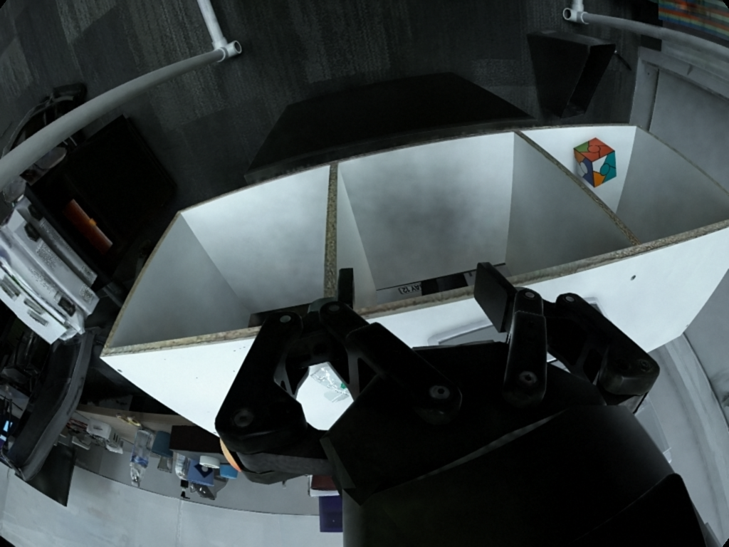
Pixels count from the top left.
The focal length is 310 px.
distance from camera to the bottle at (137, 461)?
26.3 in

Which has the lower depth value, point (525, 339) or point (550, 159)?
Point (525, 339)

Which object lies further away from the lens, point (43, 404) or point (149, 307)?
Point (43, 404)

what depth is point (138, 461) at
26.4 in

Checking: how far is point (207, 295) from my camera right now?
20.9 in

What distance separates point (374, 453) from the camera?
2.5 in

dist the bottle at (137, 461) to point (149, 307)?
29.3 in

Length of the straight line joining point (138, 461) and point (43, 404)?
19.9 in

